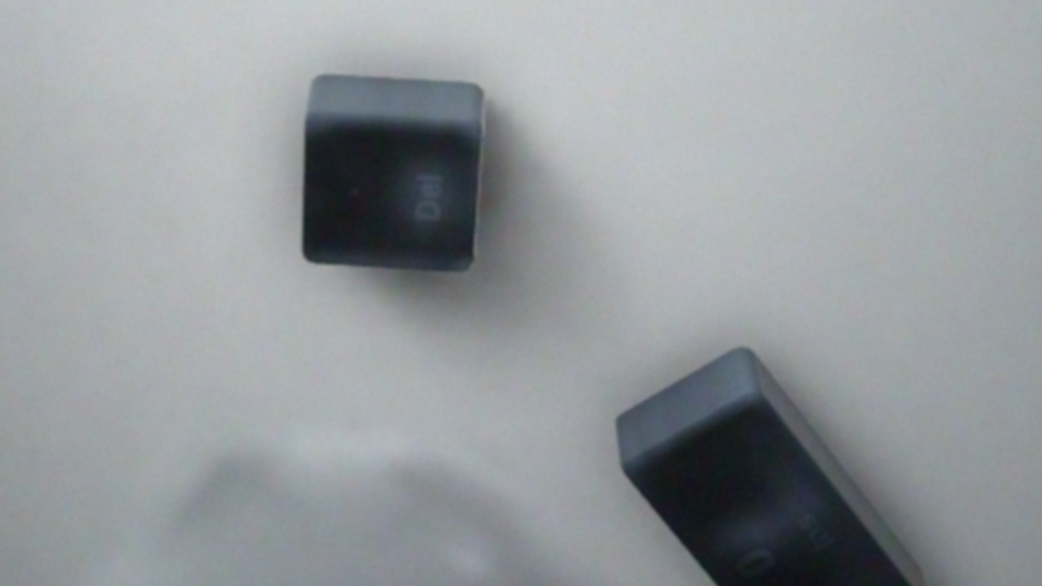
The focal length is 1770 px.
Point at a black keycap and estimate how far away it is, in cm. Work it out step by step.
Position in the image: (415, 189)
Edge pixels: (385, 268), (396, 79)
Size in pixels = √((396 − 385)² + (268 − 79)²) = 189 px
Real size ≈ 1.7 cm
Depth = focal length × real size ÷ size in pixels = 1770 × 1.7 ÷ 189 = 15.9 cm
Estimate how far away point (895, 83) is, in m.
0.163
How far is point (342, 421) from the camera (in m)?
0.178
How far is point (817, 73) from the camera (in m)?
0.162
